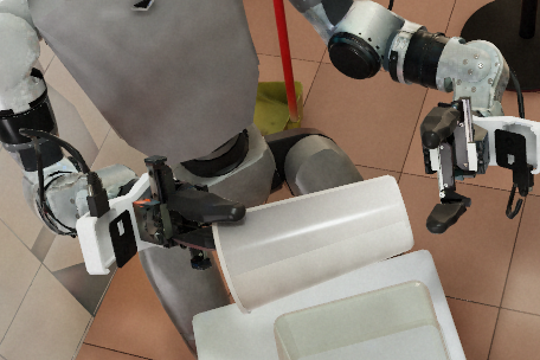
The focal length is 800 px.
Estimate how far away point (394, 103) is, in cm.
202.0
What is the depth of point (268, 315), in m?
0.949
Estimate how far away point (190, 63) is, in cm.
85.0
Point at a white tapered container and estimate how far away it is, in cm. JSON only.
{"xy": [357, 230], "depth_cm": 63.4}
